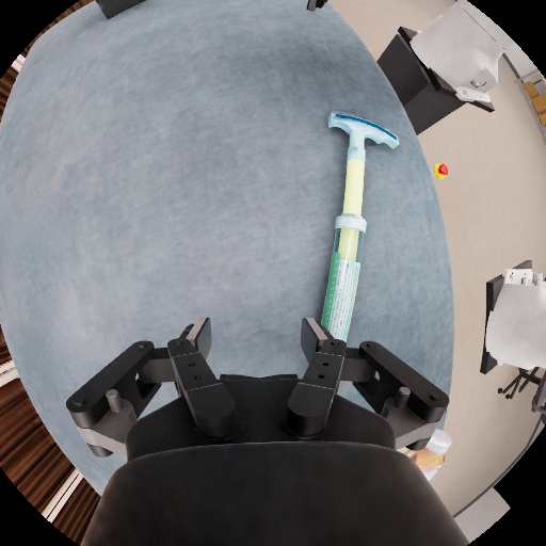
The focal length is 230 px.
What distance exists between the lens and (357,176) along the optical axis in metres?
0.201

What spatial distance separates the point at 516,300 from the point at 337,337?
320mm

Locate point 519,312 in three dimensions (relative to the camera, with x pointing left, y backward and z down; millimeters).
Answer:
(-373, -200, 60)

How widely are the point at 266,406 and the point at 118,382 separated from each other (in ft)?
0.185

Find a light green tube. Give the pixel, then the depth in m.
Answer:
[343,288], 0.201 m

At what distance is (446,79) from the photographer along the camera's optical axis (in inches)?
8.40

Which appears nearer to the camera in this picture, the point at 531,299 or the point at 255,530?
the point at 255,530

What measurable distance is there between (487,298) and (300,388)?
1.287ft

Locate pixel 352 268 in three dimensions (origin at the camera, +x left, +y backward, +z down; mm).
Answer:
(-72, -200, -4)

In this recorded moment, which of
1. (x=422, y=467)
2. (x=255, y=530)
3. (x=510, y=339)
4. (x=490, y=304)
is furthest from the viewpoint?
(x=490, y=304)

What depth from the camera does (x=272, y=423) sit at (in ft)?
0.192

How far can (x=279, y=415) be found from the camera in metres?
0.062

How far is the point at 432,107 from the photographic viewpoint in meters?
0.303

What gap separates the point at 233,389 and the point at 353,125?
25.5 centimetres

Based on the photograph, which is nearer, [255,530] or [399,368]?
[255,530]

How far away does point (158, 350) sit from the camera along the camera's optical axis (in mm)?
104

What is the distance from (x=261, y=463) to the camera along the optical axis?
0.88 inches

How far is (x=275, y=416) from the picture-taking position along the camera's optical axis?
0.062 m
